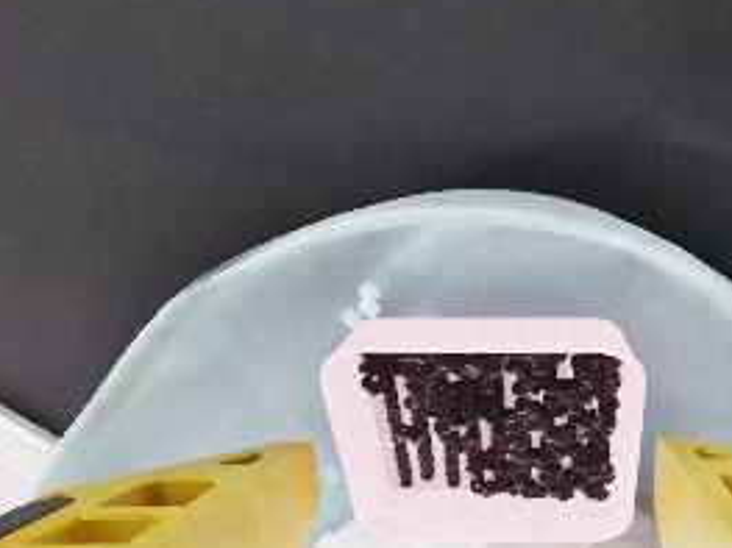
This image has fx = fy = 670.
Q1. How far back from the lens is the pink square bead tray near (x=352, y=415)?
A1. It's 12.4 cm away.

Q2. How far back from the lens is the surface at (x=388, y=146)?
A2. It's 10.2 cm away.

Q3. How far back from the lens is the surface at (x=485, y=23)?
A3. It's 8.6 cm away.

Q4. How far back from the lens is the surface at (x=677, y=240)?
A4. It's 9.9 cm away.

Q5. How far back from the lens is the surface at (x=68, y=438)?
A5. It's 10.9 cm away.

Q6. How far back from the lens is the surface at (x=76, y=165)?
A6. It's 11.7 cm away.

